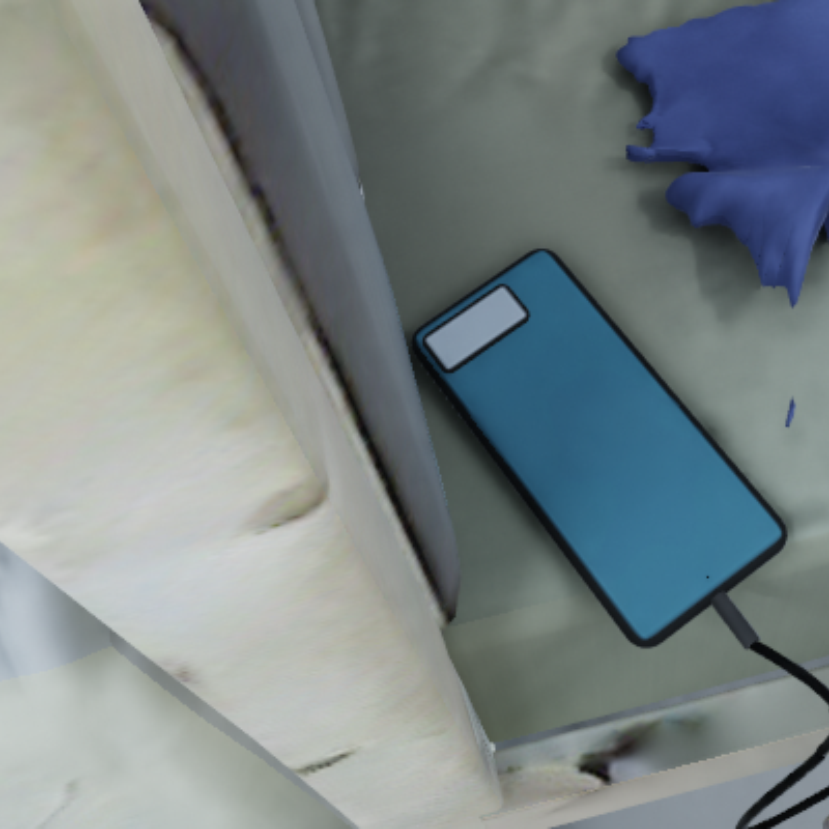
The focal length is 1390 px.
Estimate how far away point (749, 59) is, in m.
0.58
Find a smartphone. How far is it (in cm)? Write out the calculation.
Location: (629, 479)
Endpoints: (482, 284), (715, 594)
Size in the image = √((715 − 482)² + (594 − 284)²) = 388 px
Real size ≈ 15.3 cm
Distance = focal length × real size ÷ size in the image = 1390 × 15.3 ÷ 388 = 54.8 cm
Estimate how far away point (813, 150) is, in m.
0.56
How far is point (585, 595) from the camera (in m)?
0.51
